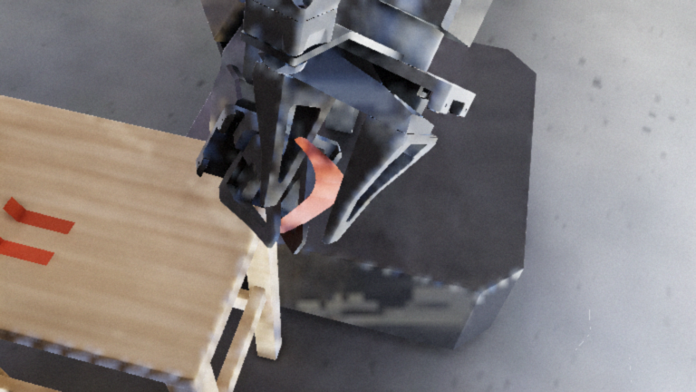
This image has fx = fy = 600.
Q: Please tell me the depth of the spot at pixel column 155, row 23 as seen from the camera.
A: Somewhere near 1.7 m.
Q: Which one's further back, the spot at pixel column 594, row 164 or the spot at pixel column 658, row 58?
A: The spot at pixel column 658, row 58 is further.
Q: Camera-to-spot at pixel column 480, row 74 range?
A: I'd say 1.2 m.
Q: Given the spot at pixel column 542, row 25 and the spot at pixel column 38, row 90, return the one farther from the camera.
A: The more distant is the spot at pixel column 542, row 25.
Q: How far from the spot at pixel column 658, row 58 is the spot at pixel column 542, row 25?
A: My estimate is 0.3 m.
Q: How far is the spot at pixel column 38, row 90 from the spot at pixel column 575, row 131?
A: 1.3 m
